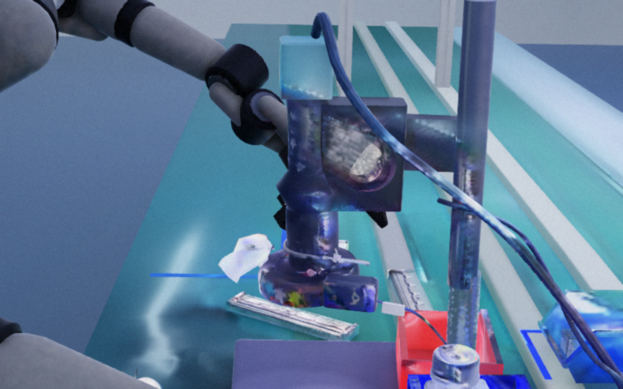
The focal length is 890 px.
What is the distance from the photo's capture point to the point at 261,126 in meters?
1.089

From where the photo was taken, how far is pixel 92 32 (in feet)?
3.881

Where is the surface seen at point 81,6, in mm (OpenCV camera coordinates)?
(-300, -245, 1164)

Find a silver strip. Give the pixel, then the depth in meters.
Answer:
(341,330), 1.155 meters

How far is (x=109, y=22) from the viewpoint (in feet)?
3.779

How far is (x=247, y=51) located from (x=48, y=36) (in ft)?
0.893

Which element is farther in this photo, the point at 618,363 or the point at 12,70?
the point at 618,363

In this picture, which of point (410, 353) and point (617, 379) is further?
point (410, 353)

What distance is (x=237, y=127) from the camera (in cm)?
111.4

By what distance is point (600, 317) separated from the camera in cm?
109.6

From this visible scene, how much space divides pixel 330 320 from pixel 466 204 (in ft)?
1.459

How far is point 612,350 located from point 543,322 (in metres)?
0.109

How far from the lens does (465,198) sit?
30.64 inches

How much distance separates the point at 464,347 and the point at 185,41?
53.3cm

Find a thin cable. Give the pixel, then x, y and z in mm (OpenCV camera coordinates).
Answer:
(580,341), at (230, 126, 765)

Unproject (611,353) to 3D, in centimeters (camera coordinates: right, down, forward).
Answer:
(33.7, 17.9, 100.3)

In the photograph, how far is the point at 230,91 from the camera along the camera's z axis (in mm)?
1103

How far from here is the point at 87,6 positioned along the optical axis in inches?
45.64

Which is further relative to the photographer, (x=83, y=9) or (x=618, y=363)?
(x=83, y=9)
